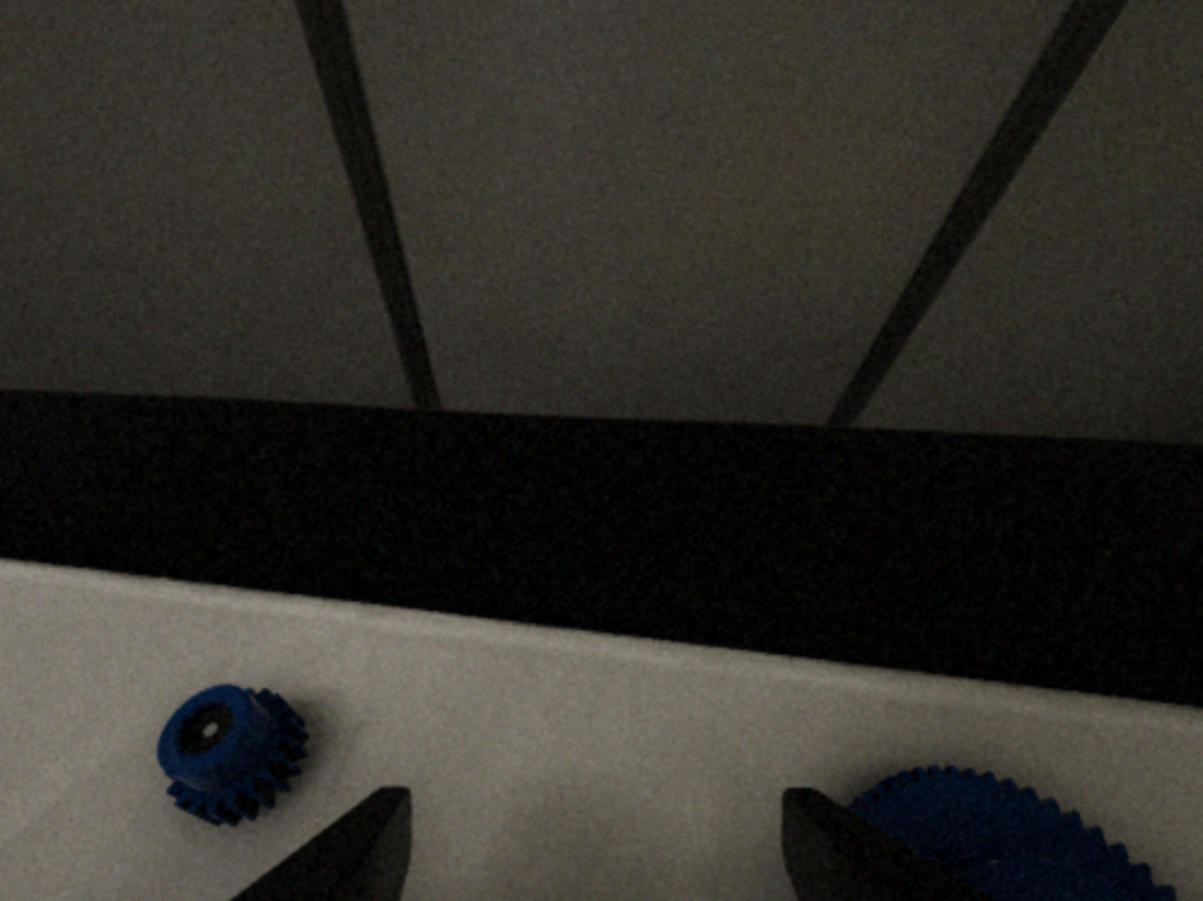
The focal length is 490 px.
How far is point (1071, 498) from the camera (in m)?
0.164
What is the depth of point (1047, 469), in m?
0.174
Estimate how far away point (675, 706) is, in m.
0.110
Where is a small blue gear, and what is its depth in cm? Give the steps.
Pixel: (254, 754)
Endpoints: (182, 705), (275, 798)
Apparent span = √((275 − 182)² + (798 − 705)²) = 132 px
Real span ≈ 2.6 cm
Distance from the camera = focal length × real span ÷ apparent span = 490 × 2.6 ÷ 132 = 9.7 cm
